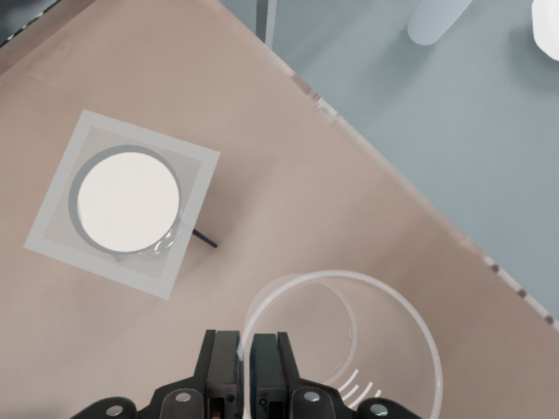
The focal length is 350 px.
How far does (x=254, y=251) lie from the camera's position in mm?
405

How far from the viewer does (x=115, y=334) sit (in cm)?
37.5

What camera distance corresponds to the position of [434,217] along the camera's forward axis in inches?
16.99

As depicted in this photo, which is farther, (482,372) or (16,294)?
(482,372)

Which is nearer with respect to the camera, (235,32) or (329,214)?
(329,214)

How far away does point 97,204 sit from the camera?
10.86 inches

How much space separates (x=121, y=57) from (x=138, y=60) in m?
0.022

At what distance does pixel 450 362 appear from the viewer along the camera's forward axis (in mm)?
404

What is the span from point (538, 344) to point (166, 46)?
562 mm

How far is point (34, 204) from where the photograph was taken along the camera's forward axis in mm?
390

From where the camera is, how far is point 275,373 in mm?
126

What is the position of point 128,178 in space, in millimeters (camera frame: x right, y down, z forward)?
(-126, -26, 282)

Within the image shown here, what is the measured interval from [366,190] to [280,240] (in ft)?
0.390

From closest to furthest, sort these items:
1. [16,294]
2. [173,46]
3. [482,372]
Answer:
[16,294], [482,372], [173,46]

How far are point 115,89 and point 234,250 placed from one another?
25.2cm

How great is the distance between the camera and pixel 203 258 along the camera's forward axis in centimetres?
39.8

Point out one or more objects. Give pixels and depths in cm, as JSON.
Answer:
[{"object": "wire gauze", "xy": [119, 214], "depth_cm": 27.6}]

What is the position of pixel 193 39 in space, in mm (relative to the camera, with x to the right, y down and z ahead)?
(-112, -221, 445)
